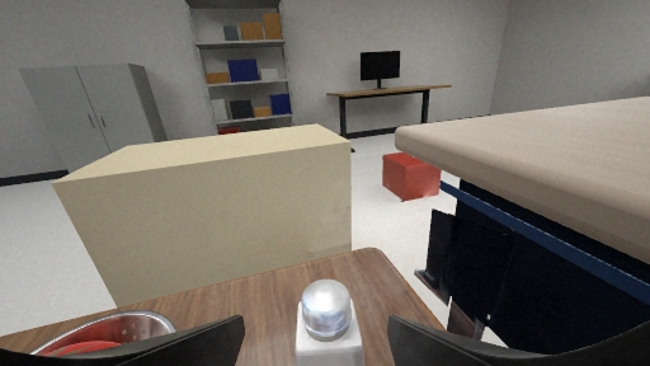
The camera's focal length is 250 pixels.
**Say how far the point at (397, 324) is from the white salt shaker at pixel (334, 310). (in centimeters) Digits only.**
2.7

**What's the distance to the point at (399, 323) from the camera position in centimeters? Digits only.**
9.6

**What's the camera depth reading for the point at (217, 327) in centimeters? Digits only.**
8.7

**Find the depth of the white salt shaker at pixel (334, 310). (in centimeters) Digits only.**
10.8

